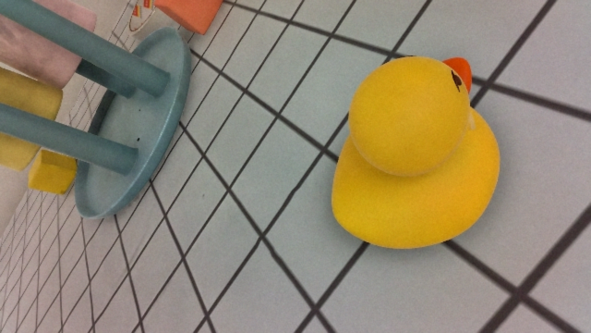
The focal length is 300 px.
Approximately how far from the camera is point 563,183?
77 millimetres

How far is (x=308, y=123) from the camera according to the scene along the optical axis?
14.1 cm

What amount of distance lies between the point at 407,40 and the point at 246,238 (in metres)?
0.11

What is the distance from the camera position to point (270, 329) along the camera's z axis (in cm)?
11.8

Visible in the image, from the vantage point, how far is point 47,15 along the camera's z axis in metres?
0.20

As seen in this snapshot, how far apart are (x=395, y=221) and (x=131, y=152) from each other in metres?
0.23

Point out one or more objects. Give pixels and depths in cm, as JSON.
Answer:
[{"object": "yellow block", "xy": [54, 171], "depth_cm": 33.3}, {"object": "yellow duck", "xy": [446, 150], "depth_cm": 6.8}, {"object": "blue cup stand", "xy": [145, 98], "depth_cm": 27.7}]

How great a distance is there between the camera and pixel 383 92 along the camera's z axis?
0.222ft

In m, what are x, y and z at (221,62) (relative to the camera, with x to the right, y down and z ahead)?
(-0.052, -0.073, 0.214)

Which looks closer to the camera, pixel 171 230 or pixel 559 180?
pixel 559 180

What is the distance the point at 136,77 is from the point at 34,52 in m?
0.07

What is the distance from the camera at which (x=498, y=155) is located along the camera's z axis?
0.08 metres

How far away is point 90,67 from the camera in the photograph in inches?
10.74

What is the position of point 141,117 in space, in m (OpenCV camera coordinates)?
(-0.135, -0.043, 0.268)

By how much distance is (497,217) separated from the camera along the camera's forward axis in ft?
0.27

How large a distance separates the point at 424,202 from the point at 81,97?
0.53 metres

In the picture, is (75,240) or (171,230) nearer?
(171,230)

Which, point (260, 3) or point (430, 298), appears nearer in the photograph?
point (430, 298)
